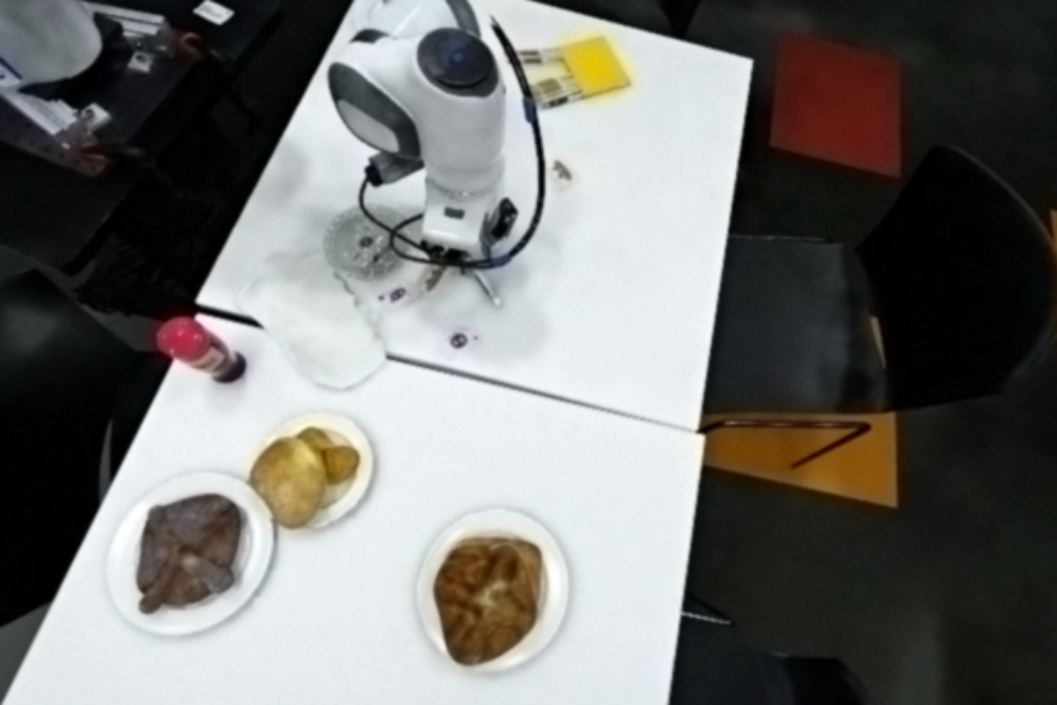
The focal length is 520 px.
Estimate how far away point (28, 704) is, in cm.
58.3
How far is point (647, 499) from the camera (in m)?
0.718
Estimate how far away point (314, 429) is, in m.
0.692
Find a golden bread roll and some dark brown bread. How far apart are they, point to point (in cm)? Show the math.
Golden bread roll: pixel (288, 489), depth: about 61.1 cm
Dark brown bread: pixel (179, 566), depth: about 60.4 cm
Offset across the image: about 15.2 cm
Depth offset = 61.1 - 60.4 = 0.7 cm
Distance = sqrt(offset across the image^2 + depth offset^2) = sqrt(15.2^2 + 0.7^2) = 15.2 cm
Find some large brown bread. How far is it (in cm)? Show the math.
Location: (475, 606)
Edges: (438, 612), (533, 590)
Size in pixels = sqrt((533 - 438)^2 + (612 - 590)^2) = 98 px
Real size: about 10.8 cm
Distance from the camera = focal length * real size / size in pixels = 520 * 10.8 / 98 = 57.3 cm
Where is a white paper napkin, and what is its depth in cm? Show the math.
Location: (308, 329)
Edges: (284, 349), (348, 286)
Size in pixels = sqrt((348 - 284)^2 + (349 - 286)^2) = 90 px
Real size: about 12.8 cm
Distance from the camera = focal length * real size / size in pixels = 520 * 12.8 / 90 = 74.0 cm
